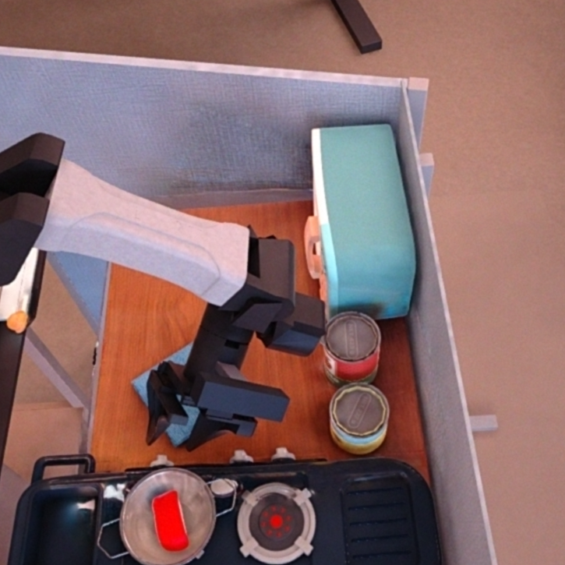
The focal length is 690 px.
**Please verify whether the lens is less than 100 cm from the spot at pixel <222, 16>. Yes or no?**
No.

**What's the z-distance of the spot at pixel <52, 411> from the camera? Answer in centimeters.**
Approximately 144 cm.

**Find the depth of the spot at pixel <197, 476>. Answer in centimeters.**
Approximately 72 cm.

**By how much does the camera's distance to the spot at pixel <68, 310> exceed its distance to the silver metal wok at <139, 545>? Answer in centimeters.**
Approximately 107 cm.

